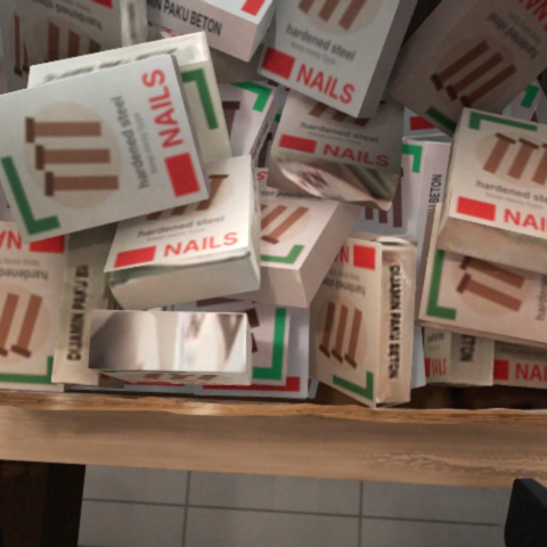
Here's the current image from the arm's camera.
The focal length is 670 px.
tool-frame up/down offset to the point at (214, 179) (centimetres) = 1.8 down
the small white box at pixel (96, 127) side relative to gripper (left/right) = left
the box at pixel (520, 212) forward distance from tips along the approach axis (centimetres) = 22.3
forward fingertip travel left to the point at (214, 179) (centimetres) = 24.9
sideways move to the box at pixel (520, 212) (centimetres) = 12.3 right
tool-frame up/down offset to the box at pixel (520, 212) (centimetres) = 2.7 down
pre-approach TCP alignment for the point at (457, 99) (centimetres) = 10.5 right, then 1.4 up
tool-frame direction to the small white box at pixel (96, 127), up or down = up
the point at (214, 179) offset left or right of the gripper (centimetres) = 3.0 left
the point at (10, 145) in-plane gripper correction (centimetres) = 11.9 left, then 1.0 up
